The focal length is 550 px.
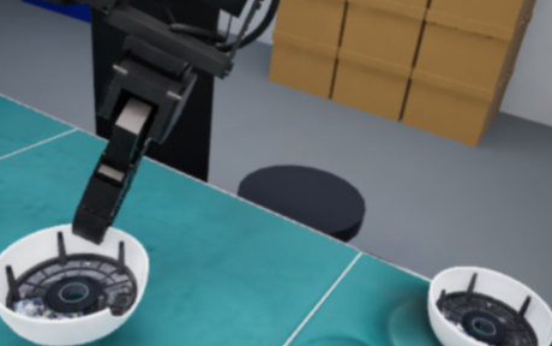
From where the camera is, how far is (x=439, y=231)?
207.6cm

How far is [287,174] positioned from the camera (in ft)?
4.488

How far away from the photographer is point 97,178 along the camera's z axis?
0.440m

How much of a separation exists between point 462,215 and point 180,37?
1.973 meters

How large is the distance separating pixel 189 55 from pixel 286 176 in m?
0.956

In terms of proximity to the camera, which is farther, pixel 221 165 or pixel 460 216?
pixel 221 165

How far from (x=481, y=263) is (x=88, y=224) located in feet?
5.676

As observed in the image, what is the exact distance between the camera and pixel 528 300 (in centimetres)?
54.6

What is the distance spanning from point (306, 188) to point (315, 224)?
5.91 inches

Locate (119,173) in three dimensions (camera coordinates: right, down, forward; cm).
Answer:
(-12.5, 0.0, 44.4)

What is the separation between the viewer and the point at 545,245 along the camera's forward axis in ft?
6.805

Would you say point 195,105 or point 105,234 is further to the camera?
point 195,105

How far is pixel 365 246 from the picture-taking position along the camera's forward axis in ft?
6.342

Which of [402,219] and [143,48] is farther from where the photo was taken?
[402,219]

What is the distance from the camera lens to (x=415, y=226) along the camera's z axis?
2086 mm

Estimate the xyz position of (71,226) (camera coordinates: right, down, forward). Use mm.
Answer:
(-179, 47, 487)

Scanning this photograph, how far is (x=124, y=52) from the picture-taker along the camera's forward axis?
0.881 m
